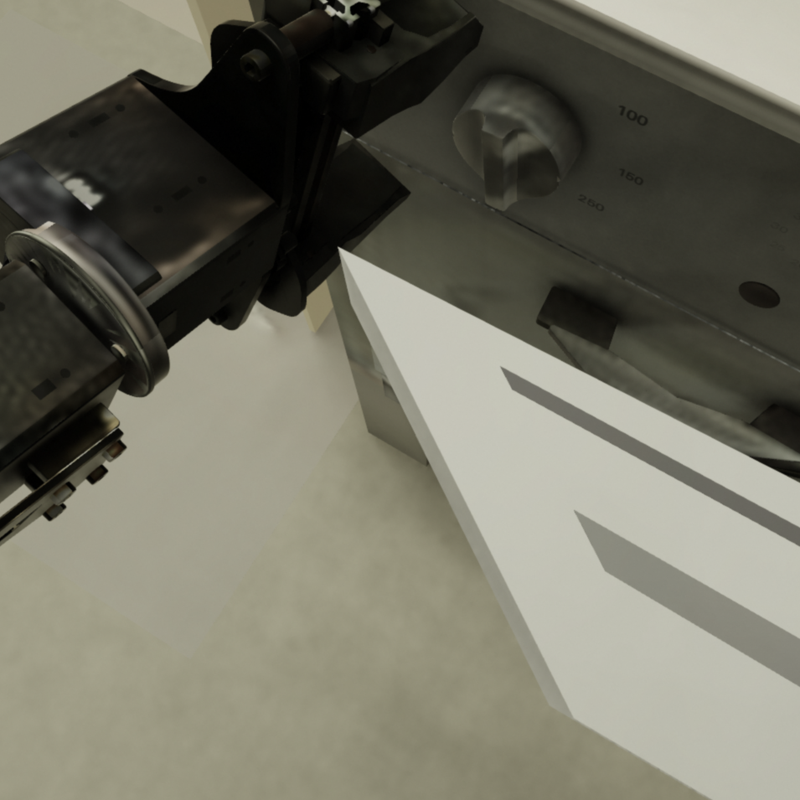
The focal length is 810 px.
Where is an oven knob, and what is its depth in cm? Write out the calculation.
Pixel: (534, 124)
Edge pixels: (486, 77), (548, 195)
Size in pixels = sqrt((548 - 486)**2 + (195 - 77)**2) = 133 px
Physical size ~ 4.0 cm
Distance from the camera = focal length * physical size / size in pixels = 810 * 4.0 / 133 = 24.4 cm
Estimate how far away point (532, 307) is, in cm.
36.7
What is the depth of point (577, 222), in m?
0.288
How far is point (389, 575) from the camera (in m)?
0.821
